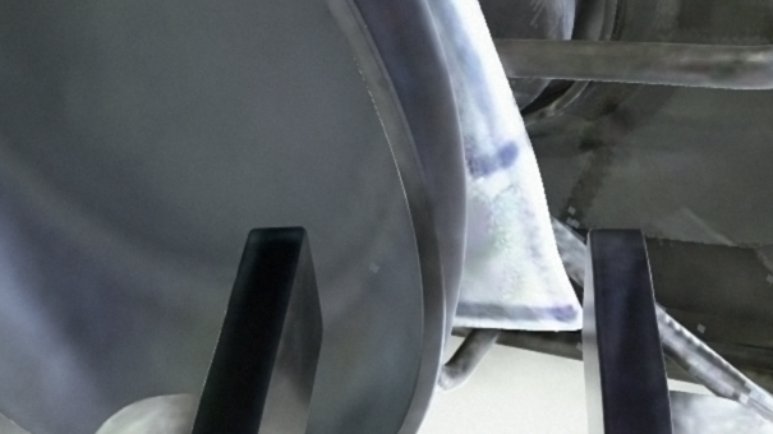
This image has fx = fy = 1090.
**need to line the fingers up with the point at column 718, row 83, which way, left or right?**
Right

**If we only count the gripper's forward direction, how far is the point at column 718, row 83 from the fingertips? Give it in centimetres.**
4.3 centimetres

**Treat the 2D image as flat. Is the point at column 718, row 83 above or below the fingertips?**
Above

